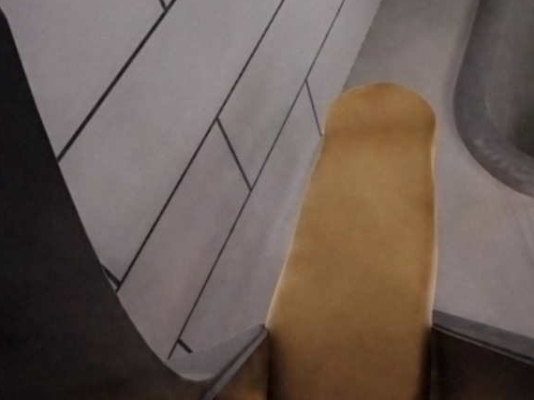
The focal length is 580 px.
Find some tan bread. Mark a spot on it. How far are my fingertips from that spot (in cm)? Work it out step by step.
Where the fingertips would meet: at (342, 341), depth ≈ 12.3 cm
Tan bread: at (336, 328), depth ≈ 11.2 cm
Ahead = object depth - fingertip depth = 11.2 - 12.3 = -1.1 cm
Right of the fingertips ≈ -0.2 cm
Down from the fingertips ≈ -0.7 cm
Total distance = sqrt(ahead^2 + right^2 + down^2) = sqrt((-1.1)^2 + (-0.2)^2 + (-0.7)^2) = 1.3 cm
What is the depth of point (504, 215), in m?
0.200
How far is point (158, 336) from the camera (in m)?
0.149
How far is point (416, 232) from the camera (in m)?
0.125
